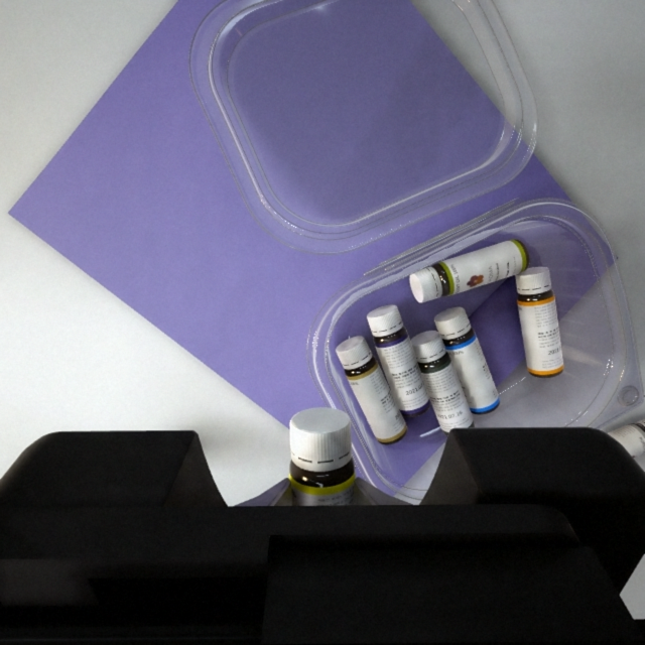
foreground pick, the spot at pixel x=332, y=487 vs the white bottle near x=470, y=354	spot at pixel x=332, y=487
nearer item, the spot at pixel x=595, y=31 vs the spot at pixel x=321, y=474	spot at pixel x=321, y=474
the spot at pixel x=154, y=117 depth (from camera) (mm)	253
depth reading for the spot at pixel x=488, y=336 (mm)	319
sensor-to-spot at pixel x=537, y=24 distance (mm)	279
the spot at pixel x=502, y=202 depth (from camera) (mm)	298
